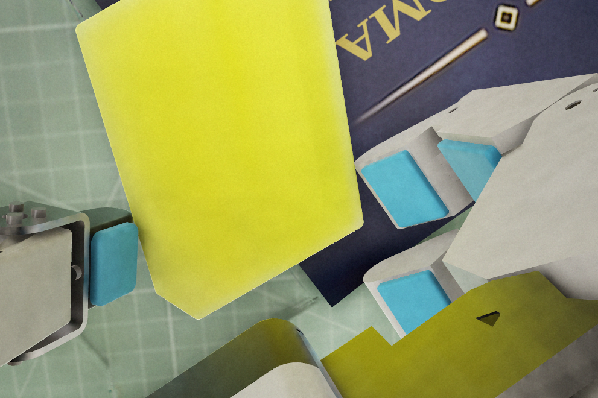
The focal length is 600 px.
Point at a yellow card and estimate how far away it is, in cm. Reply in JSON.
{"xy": [235, 73], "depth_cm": 17.1}
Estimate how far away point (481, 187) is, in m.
0.139
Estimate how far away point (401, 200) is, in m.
0.176
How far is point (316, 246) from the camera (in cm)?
19.2
